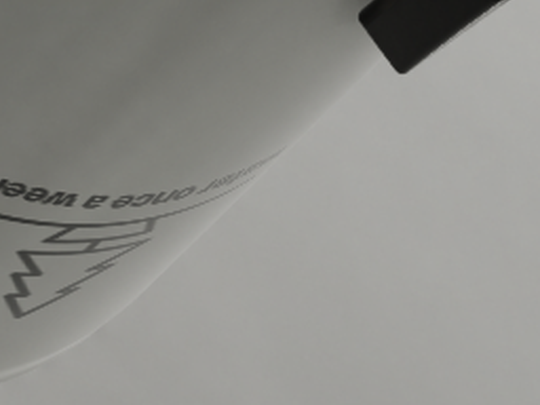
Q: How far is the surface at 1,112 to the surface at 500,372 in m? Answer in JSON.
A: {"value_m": 0.394}
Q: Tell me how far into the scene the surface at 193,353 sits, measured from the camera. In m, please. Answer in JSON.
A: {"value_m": 0.850}
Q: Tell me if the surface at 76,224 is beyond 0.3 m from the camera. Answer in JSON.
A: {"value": true}
